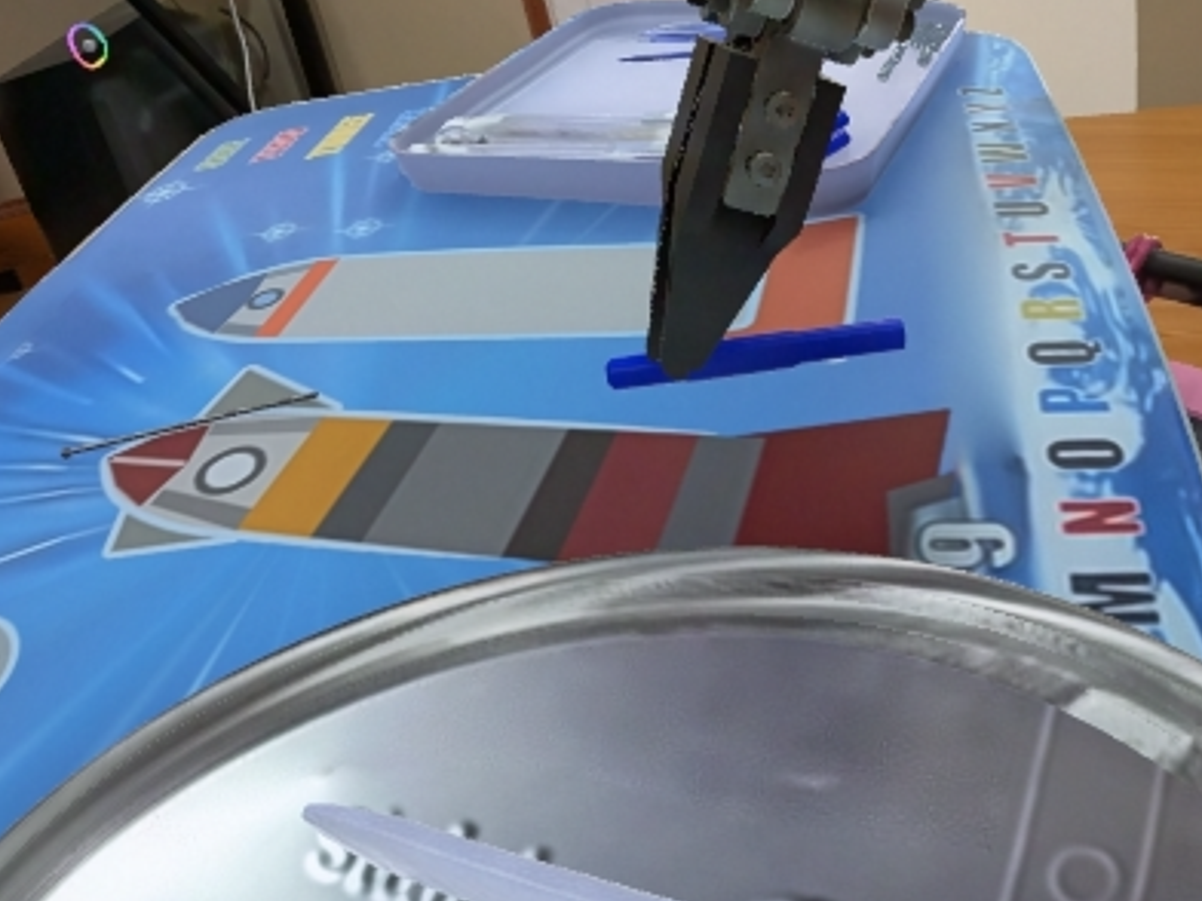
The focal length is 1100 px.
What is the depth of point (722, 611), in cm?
19.5
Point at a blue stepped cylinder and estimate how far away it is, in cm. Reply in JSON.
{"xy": [820, 344], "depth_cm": 19.2}
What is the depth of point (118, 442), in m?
0.31
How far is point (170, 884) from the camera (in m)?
0.18
